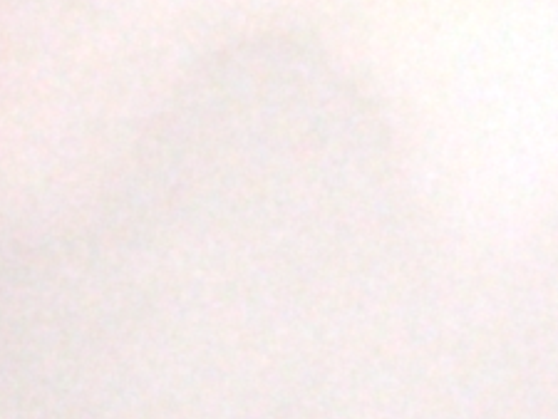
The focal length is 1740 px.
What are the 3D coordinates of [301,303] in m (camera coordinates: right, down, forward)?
(0.005, 0.021, 0.387)

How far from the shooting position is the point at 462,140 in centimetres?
41.0

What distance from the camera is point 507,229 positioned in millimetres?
396

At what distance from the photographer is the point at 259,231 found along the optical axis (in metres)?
0.40

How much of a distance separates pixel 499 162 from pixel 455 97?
21 mm

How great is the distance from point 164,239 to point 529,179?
0.09 m

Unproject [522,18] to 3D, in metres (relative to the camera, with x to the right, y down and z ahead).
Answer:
(0.060, -0.047, 0.428)

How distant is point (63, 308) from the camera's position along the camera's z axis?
1.273 feet

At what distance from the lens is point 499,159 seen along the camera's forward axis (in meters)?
0.41

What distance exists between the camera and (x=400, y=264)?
392 mm

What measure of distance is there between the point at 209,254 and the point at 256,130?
35 mm

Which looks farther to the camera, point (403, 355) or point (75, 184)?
point (75, 184)

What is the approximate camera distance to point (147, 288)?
390mm

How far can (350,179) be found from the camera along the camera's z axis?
40.4 cm

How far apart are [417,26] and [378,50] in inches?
0.49
